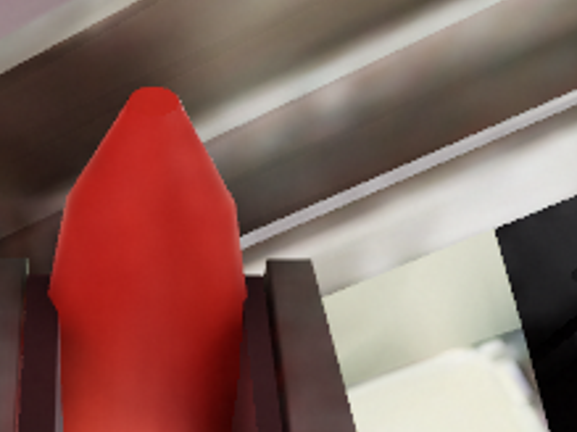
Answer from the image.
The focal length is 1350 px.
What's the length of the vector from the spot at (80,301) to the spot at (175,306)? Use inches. 0.3 inches.
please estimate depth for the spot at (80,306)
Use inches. 4.5 inches.
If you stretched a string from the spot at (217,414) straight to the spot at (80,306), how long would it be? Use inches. 0.7 inches.
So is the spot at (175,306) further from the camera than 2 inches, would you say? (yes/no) Yes.
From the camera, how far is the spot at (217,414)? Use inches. 4.9 inches.
